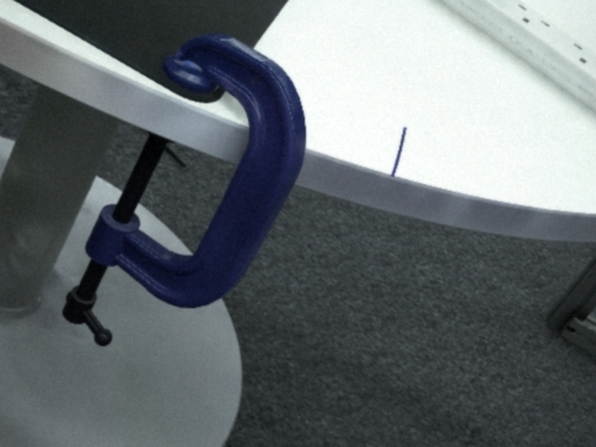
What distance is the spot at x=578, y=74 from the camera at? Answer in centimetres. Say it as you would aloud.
Eighty-three centimetres.
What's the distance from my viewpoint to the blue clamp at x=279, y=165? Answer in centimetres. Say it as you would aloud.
Fifty-six centimetres.
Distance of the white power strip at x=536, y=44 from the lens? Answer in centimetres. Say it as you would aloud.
Eighty-four centimetres.
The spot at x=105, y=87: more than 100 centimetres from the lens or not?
No.
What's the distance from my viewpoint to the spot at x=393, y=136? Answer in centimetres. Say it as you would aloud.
Sixty-four centimetres.
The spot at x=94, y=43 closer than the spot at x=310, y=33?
Yes.
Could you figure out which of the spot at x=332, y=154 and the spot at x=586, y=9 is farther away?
The spot at x=586, y=9.
